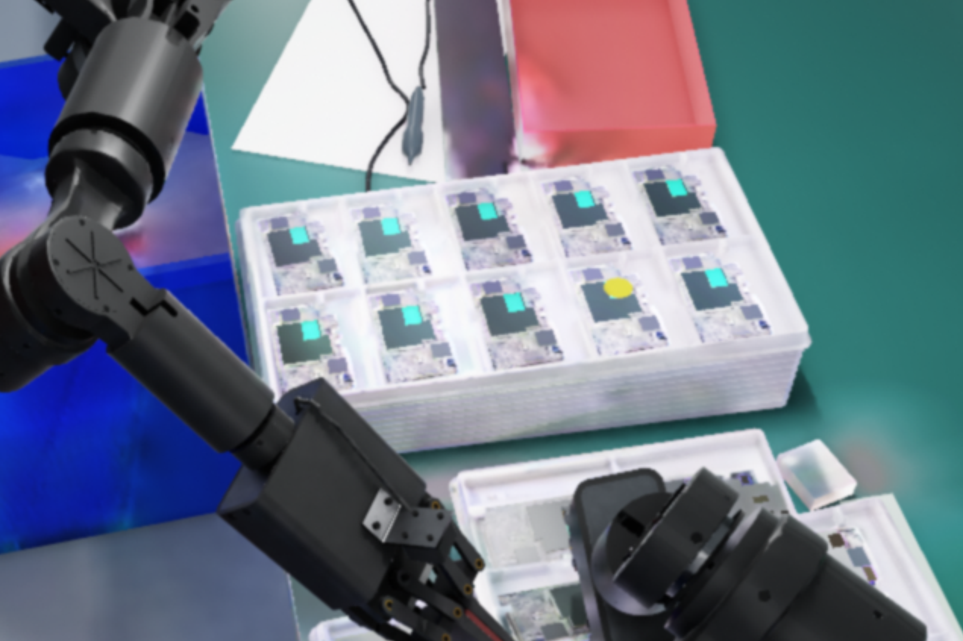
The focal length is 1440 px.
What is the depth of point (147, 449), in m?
1.893
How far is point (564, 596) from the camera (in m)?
0.943
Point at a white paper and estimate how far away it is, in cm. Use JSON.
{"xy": [299, 115], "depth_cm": 135.4}
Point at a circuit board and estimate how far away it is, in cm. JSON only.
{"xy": [495, 226], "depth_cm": 115.1}
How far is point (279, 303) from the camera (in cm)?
111.4
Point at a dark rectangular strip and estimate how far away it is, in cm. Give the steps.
Location: (475, 52)
Opposite edges: (438, 79), (506, 74)
Span in the image = √((506 − 438)² + (79 − 74)²) = 68 px
True span ≈ 6.4 cm
Depth = focal length × true span ÷ span in the image = 1440 × 6.4 ÷ 68 = 135.5 cm
